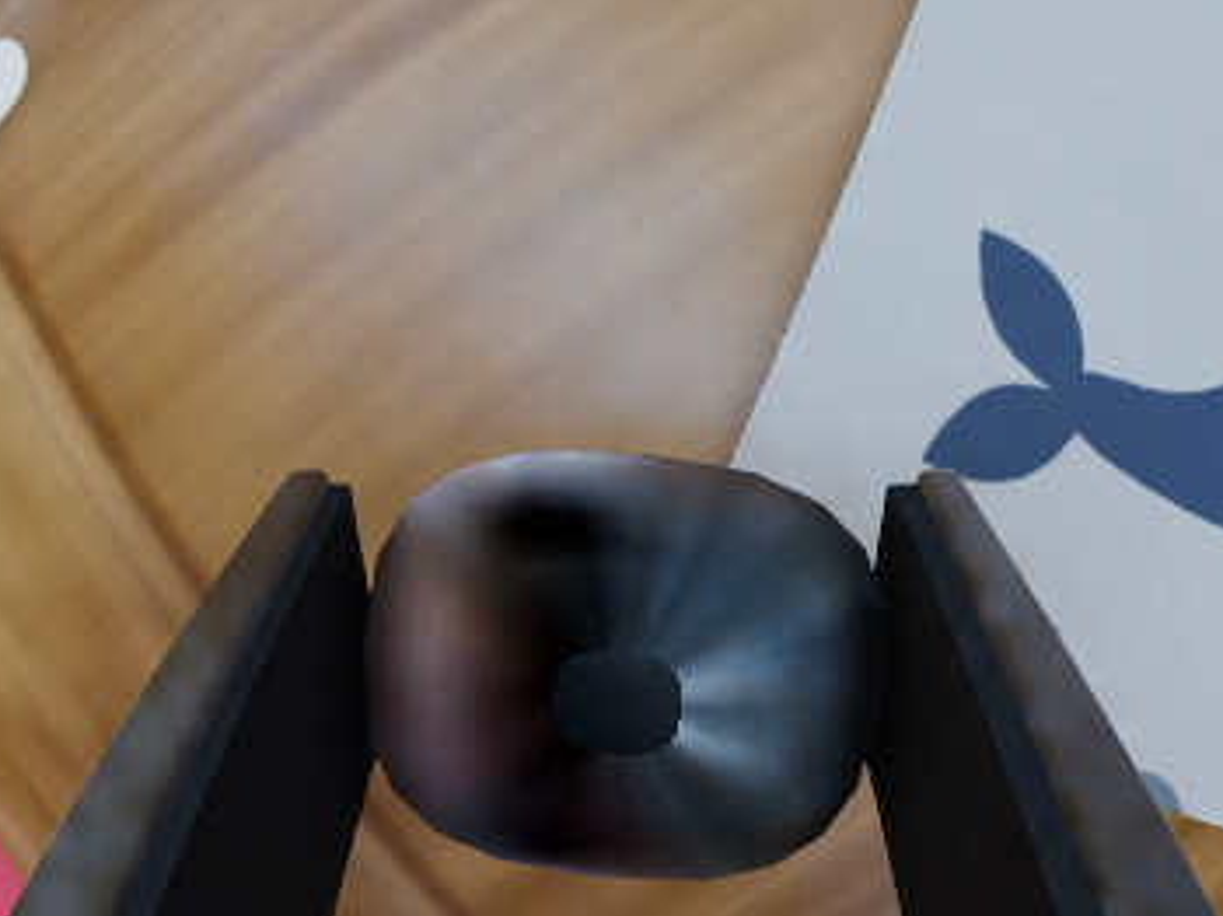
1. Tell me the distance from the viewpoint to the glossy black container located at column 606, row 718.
8.0 cm.
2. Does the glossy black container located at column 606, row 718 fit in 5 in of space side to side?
Yes.
